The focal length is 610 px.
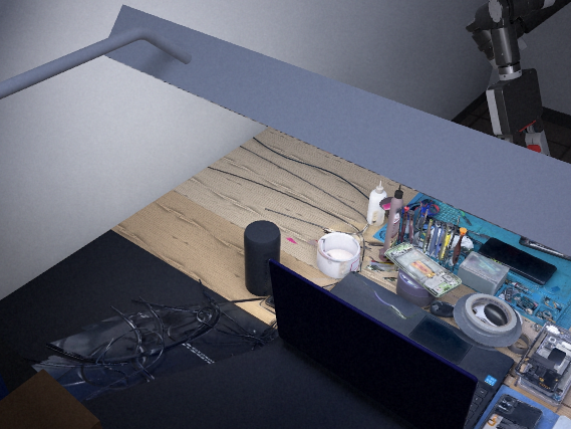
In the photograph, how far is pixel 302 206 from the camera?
1603 mm

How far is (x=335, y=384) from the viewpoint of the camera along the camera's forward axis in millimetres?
1180

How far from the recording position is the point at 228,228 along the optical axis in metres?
1.53

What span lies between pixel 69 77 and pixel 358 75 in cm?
125.9

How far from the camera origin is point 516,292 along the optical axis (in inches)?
53.85

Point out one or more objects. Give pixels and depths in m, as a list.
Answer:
- phone chassis (537,375): 1.189 m
- black phone (542,268): 1.423 m
- black laptop (386,345): 0.976 m

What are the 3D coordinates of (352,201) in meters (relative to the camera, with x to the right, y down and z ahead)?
(0.176, -0.034, 1.624)

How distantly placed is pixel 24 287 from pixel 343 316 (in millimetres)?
765

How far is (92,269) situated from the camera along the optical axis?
4.592ft

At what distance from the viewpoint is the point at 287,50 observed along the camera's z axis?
183.2 centimetres

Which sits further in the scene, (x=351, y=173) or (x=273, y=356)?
(x=351, y=173)

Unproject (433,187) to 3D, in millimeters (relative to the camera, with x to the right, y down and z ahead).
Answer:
(155, -28, 652)

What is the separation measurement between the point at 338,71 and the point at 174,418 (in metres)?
1.39

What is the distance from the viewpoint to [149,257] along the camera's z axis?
1435 mm

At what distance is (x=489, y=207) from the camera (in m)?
0.62

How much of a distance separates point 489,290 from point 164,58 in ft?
2.87

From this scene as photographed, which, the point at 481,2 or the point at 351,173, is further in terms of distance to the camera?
the point at 481,2

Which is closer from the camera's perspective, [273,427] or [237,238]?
[273,427]
